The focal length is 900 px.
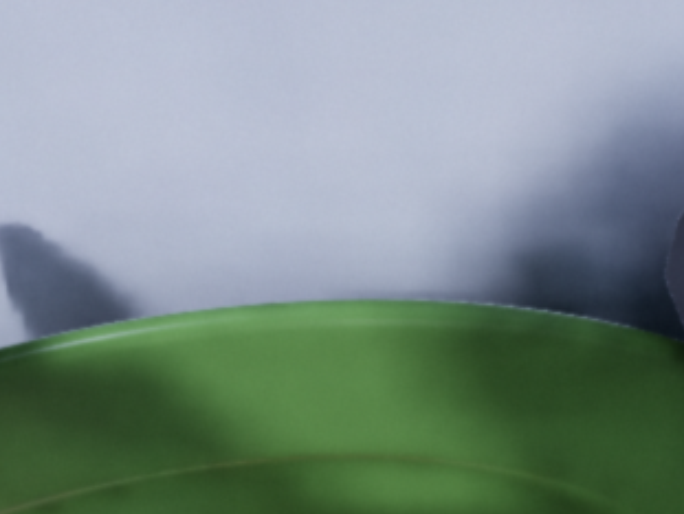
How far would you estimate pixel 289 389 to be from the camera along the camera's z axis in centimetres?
11.0

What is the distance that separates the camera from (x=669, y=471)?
0.410 feet

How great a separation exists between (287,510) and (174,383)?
0.130 feet

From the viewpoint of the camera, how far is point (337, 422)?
11.5cm

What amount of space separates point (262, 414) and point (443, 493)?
3.8 centimetres

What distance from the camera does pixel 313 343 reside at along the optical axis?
0.344ft

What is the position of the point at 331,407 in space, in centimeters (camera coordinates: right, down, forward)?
(-0.2, 1.8, 11.3)

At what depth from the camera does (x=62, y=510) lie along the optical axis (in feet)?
0.431

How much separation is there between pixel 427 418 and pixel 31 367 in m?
0.049

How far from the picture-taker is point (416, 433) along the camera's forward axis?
0.118 m

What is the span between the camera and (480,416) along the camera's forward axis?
4.58 inches

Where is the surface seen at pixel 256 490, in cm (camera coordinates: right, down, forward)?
(-1.3, 3.4, 13.4)

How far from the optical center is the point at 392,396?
0.370 feet

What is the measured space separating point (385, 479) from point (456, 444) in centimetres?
1.9

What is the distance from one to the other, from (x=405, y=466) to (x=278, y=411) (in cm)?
2.9

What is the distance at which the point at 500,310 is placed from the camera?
10.6cm

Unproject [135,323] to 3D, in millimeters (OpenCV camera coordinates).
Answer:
(-24, 8, 101)
